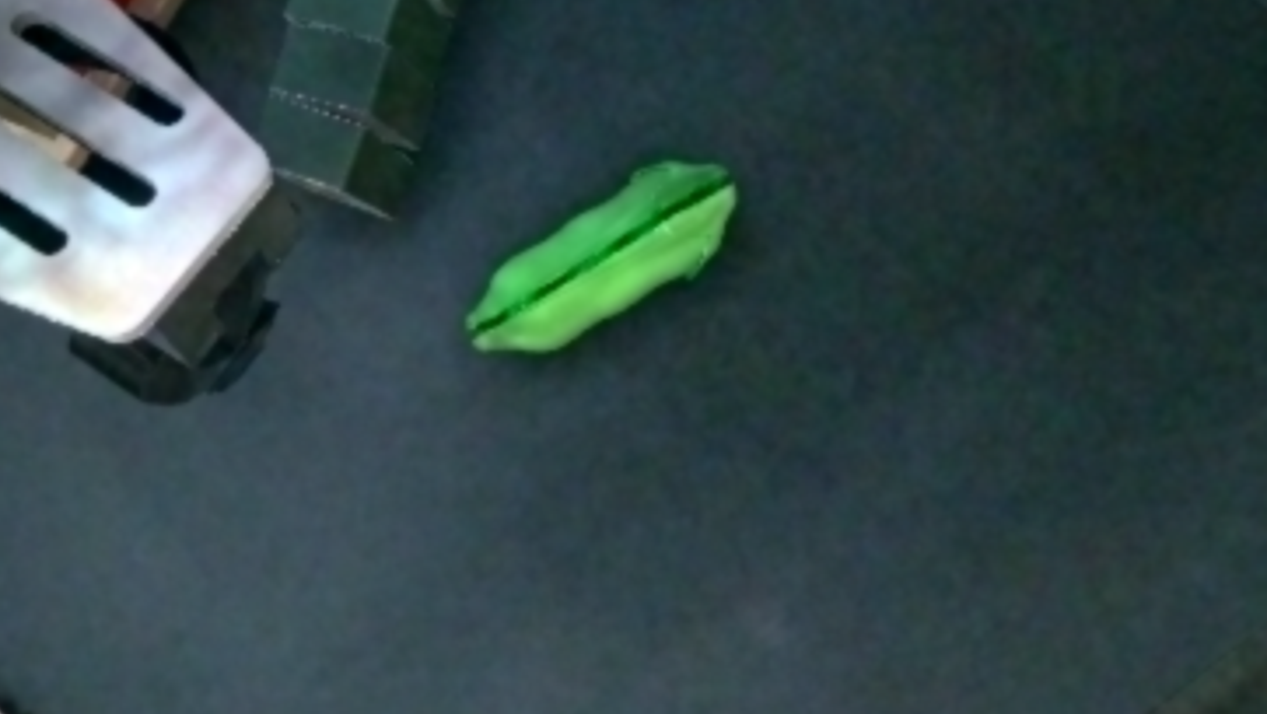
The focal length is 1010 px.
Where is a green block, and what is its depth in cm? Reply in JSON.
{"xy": [372, 78], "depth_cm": 30.7}
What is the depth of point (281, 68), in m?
0.316
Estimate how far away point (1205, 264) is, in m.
0.281
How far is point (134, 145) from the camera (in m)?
0.175
